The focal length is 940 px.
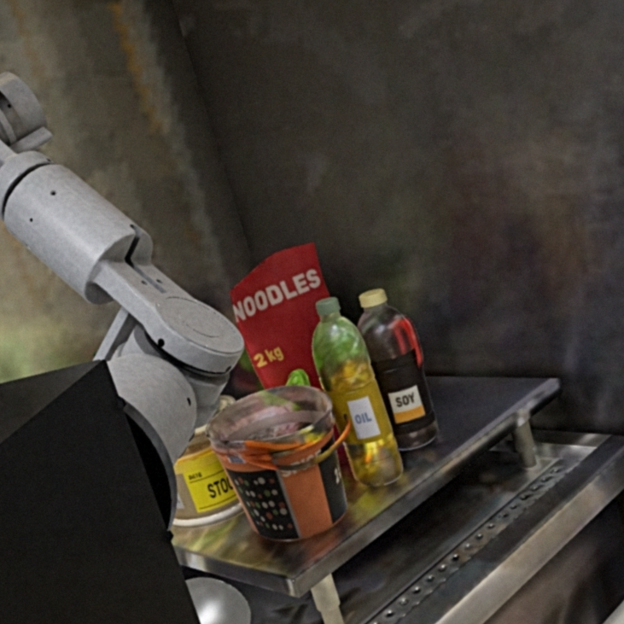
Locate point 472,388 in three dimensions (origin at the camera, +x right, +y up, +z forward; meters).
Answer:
(0.277, -0.133, 1.619)

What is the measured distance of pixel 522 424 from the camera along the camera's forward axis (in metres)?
1.526

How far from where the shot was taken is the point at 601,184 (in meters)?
1.408

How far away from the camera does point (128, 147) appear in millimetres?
1821

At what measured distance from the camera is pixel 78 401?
23.70 inches

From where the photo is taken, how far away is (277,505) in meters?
1.220

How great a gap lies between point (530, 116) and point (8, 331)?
94.3 centimetres

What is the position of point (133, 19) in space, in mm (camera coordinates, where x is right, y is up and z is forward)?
(-347, 568, 1843)

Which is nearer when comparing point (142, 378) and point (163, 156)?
point (142, 378)

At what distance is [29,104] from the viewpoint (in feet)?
3.423

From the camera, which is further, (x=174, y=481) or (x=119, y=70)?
(x=119, y=70)

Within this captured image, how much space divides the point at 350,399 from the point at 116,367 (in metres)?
0.539

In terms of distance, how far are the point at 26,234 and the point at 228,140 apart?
1.028 m

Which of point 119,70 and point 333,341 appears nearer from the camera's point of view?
point 333,341

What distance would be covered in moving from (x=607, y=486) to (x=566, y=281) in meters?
0.329

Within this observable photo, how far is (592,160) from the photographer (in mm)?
1404

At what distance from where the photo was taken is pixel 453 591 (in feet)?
3.935

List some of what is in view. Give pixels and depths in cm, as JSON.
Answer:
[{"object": "orange tub", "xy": [282, 467], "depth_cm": 119.5}, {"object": "long silver ladle", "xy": [218, 623], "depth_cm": 130.5}]
